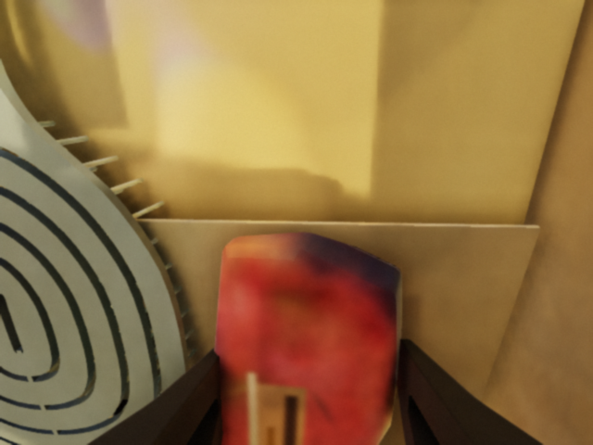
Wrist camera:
[request] Give the 3D distance separating point x=181, y=342 and point x=523, y=239. Report lengths in centimetres. A rough figure will do. Tell me briefly.
[reply] Around 10 centimeters, point to point.
[request] How far would I have to move to get from point x=577, y=150 to point x=538, y=192 in a straight line? Report lengths in centimetres. A rough figure will do. Tell me briefly.
[reply] I'd say 2 centimeters.
[request] What distance is there between point x=484, y=212 and point x=375, y=393? Report lengths in centimetres. A rough figure will do. Tell me briefly.
[reply] Estimated: 6 centimeters.
